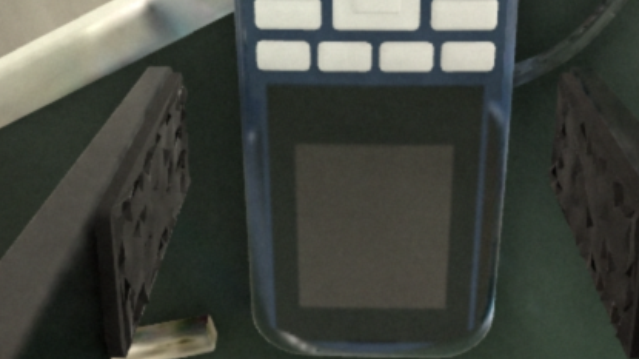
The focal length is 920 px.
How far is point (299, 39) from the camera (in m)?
0.16
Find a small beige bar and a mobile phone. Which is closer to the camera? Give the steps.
Small beige bar: pixel (199, 338), depth ≈ 20.3 cm
Mobile phone: pixel (354, 202), depth ≈ 17.4 cm
Compare the depths: 17.4 < 20.3
Closer: mobile phone
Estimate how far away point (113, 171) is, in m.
0.12
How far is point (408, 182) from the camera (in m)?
0.17
